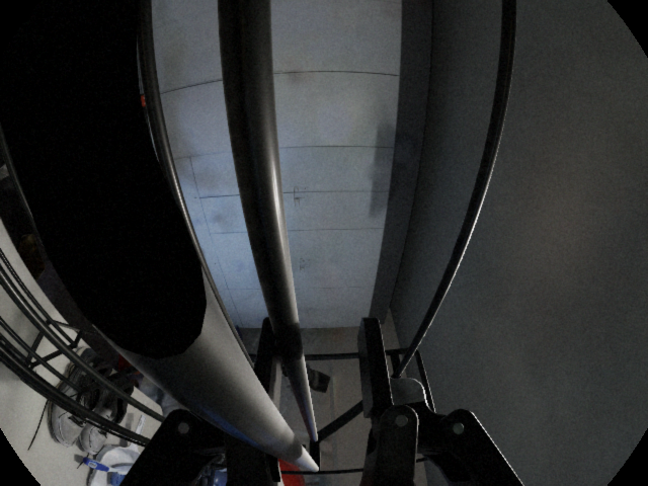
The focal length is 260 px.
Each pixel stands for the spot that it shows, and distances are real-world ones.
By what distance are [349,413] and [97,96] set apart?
0.36 meters

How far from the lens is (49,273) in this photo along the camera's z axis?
0.83 metres

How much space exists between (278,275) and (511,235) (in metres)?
1.71

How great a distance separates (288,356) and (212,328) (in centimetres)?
8.3

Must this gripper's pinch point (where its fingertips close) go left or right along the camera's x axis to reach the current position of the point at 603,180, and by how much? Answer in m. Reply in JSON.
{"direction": "right", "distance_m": 1.182}

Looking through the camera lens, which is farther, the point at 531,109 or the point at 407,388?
the point at 531,109

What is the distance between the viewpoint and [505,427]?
42.57 inches

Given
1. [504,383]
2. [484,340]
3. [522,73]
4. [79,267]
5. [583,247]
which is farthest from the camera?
[484,340]

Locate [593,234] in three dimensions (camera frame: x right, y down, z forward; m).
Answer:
(1.184, -0.038, 0.679)

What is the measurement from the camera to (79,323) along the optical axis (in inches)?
40.33

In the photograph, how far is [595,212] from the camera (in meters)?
0.66

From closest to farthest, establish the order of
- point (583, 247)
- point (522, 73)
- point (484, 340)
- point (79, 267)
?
point (79, 267) → point (583, 247) → point (522, 73) → point (484, 340)

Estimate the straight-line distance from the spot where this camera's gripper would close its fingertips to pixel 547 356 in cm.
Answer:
154.9

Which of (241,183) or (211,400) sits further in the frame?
(241,183)

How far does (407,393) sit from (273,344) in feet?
0.16

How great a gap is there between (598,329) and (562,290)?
0.30 meters

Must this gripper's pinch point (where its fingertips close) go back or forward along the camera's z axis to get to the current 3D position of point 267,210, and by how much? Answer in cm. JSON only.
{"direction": "back", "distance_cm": 5.4}

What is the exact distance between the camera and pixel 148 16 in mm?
73

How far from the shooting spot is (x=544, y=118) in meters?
0.89

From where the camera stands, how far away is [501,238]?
1406mm

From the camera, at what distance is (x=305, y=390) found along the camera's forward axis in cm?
11.8

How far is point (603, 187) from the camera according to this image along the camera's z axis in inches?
23.54

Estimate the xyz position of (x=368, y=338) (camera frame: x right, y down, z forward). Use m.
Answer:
(0.016, 0.035, 0.088)

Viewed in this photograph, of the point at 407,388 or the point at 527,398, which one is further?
the point at 527,398

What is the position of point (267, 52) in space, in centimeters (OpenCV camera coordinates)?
(-0.9, -3.2, 3.4)

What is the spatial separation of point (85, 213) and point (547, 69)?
1656mm

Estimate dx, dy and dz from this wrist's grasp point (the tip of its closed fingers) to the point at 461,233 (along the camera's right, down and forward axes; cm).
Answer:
(10.1, -4.3, 6.5)
